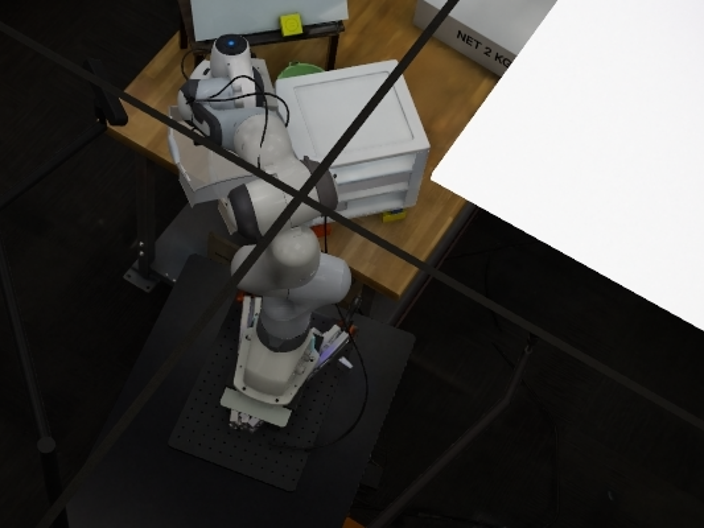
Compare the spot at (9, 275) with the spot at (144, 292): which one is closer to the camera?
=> spot at (9, 275)
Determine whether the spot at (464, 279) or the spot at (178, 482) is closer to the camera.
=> spot at (178, 482)
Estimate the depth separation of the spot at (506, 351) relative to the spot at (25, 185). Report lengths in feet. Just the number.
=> 4.3
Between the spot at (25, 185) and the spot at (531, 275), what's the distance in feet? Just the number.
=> 6.3
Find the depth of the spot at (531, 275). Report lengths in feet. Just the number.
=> 15.1
